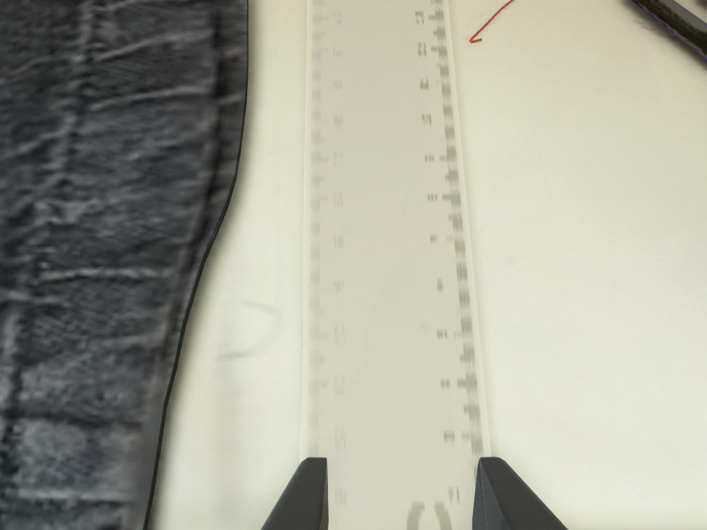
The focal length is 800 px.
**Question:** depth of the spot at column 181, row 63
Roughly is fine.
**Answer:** Roughly 18 cm

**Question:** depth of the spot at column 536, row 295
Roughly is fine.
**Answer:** Roughly 16 cm

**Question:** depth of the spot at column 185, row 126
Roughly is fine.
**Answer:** Roughly 17 cm

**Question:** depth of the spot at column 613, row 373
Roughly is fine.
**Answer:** Roughly 15 cm

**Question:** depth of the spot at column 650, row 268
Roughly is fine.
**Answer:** Roughly 16 cm

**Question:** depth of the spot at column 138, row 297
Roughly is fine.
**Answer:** Roughly 15 cm

